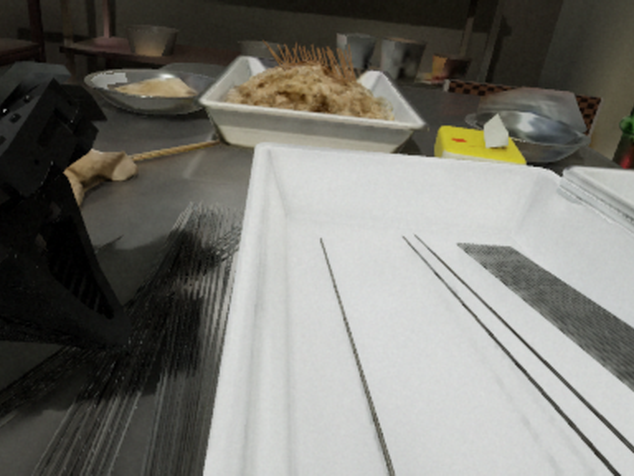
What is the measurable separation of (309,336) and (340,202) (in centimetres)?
18.0

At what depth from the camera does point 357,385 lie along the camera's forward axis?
0.911 feet

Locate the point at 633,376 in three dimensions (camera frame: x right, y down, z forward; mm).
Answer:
(150, 66, 254)

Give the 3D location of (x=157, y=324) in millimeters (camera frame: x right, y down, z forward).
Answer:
(-97, 53, 307)

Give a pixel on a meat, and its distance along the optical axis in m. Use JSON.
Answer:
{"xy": [334, 98], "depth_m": 0.661}

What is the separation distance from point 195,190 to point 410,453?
1.107 ft

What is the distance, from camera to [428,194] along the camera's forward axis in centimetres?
47.1

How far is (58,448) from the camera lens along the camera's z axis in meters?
0.216

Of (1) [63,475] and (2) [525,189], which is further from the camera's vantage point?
(2) [525,189]

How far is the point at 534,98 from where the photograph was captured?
0.814m

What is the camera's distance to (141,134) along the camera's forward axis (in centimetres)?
63.8

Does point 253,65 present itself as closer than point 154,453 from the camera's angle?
No

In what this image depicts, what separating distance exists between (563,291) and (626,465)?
0.420 ft

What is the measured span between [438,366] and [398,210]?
0.640ft

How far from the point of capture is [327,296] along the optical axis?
1.155 ft

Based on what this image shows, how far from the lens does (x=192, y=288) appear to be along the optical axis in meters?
0.335

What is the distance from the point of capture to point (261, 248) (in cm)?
28.8

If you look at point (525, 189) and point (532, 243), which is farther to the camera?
point (525, 189)
